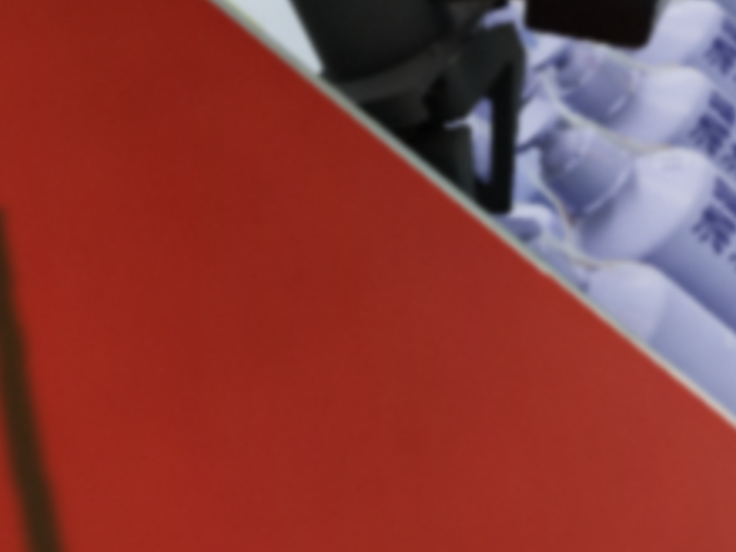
<question>How much larger is the depth of pixel (339, 276) than that of pixel (61, 536) (centimetres)? Just the number.</question>
<answer>8.3</answer>
<question>What's the depth of pixel (483, 536) in this frame (centimetres)? Just the number.</question>
<answer>27.9</answer>
<question>Tell me the distance between the camera and pixel (108, 339). Use centimetres. Just the number.</question>
<answer>23.2</answer>
<question>Give the depth of pixel (386, 21) relative to the camera. Use centimetres. Just the number.</question>
<answer>35.0</answer>
<question>what is distance of pixel (379, 245) to the camera
Use centimetres. Just the number.</question>
<answer>30.4</answer>
<question>Camera distance of pixel (516, 460) (centimetres)? Just the number.</question>
<answer>30.0</answer>
<question>Calculate the distance from pixel (386, 21) to pixel (61, 536). Use centimetres. Just the number.</question>
<answer>22.5</answer>
